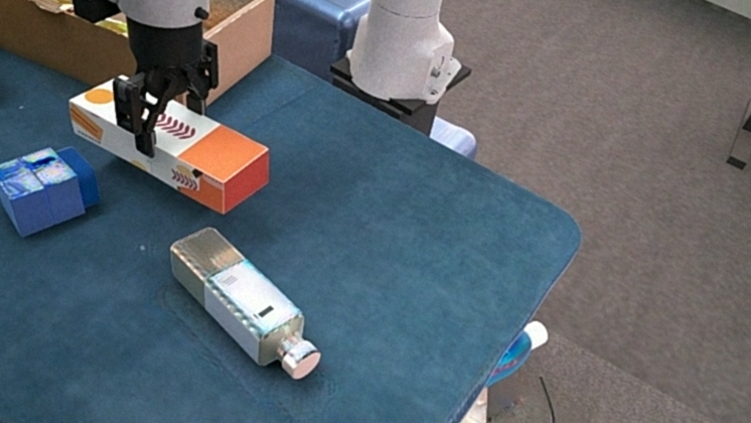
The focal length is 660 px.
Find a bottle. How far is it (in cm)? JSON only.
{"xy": [223, 282], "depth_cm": 70.2}
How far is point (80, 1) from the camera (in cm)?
66.3
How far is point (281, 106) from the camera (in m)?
1.029
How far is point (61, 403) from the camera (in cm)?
63.3
